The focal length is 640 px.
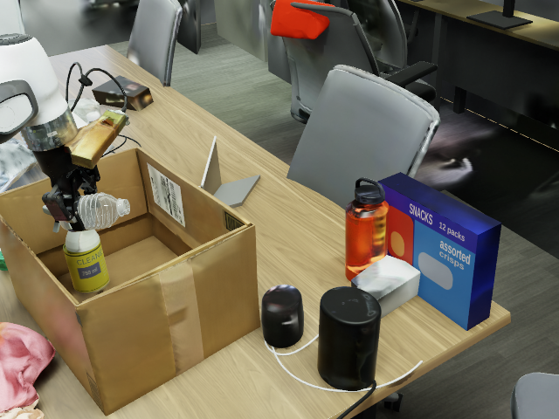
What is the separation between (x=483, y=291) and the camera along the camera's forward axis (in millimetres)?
1294

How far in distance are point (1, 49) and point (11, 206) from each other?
0.526 m

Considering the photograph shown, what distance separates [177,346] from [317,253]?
1.588 ft

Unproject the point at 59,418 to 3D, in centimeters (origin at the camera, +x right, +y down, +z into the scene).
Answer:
(-40.1, 38.2, 117.2)

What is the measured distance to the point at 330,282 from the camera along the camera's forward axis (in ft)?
4.830

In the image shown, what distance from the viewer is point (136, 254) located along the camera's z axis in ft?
5.205

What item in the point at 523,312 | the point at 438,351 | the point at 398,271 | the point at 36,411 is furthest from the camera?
the point at 523,312

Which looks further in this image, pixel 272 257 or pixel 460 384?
pixel 460 384

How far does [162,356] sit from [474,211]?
67.8 cm

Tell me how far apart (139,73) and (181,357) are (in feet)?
5.858

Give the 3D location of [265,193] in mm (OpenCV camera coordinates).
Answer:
(-39, -46, 1831)

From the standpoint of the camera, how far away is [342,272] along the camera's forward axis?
4.923 feet

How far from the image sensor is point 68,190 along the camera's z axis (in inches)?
43.31

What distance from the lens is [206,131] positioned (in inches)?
86.95

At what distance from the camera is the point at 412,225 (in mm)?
1363

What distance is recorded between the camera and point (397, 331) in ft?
4.345

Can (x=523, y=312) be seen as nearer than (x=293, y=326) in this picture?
No

